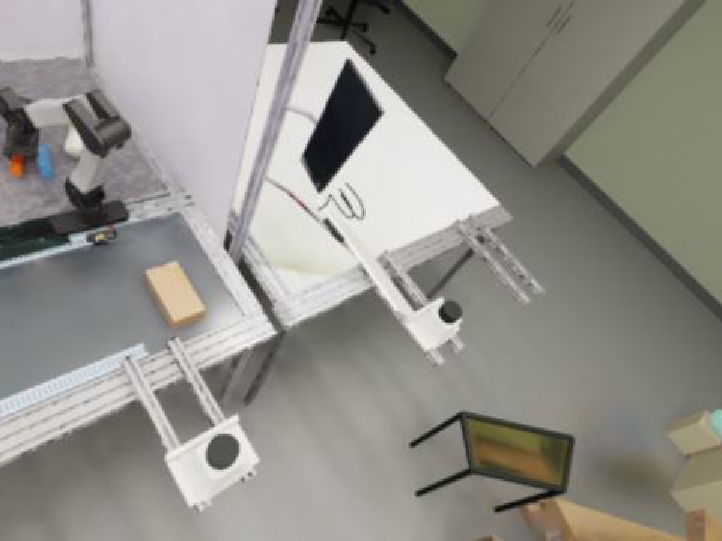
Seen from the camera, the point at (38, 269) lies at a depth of 1.18 metres.
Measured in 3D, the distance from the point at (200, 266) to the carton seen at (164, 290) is 0.16 metres.
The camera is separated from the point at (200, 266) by 1.39 metres.
